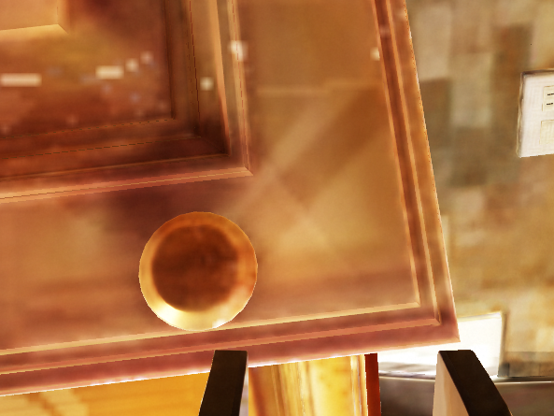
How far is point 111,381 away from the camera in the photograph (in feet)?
0.704

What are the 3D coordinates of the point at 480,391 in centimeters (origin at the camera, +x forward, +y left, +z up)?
(12.8, -3.5, -3.1)

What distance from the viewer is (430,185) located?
0.221m

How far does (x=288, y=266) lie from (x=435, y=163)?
31.49 inches

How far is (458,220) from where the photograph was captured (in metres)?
1.032

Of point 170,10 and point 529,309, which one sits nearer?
point 170,10

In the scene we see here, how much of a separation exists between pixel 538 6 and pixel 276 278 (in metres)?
0.773

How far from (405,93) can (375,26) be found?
2.3cm

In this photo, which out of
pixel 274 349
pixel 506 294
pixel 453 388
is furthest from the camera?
pixel 506 294

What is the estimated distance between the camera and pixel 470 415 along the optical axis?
0.120 m

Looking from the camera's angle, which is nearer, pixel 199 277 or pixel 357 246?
pixel 199 277

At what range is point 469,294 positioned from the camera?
1106 mm

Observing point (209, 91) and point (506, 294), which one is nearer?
point (209, 91)

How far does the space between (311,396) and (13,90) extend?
1.495ft

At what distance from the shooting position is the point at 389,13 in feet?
0.759

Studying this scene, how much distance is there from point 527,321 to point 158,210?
3.372 ft

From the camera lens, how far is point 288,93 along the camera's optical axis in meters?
0.223

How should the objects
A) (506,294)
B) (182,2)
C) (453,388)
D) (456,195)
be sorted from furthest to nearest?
(506,294), (456,195), (182,2), (453,388)

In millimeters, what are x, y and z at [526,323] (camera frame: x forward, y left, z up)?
(1143, -384, -178)

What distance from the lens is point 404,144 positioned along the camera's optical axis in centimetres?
22.1

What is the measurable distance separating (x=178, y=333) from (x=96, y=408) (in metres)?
0.456

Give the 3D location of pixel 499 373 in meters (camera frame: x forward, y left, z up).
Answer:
(1.198, -0.357, -0.266)

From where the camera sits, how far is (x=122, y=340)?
0.211 m
